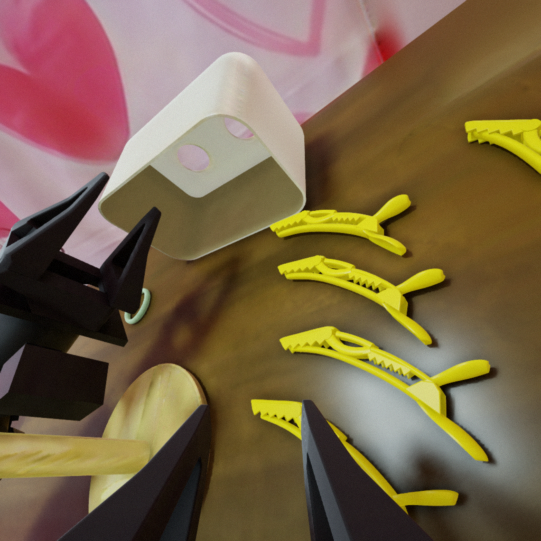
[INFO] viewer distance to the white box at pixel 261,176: 310 mm.
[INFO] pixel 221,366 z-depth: 227 mm.
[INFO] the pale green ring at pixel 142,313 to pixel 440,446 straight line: 300 mm.
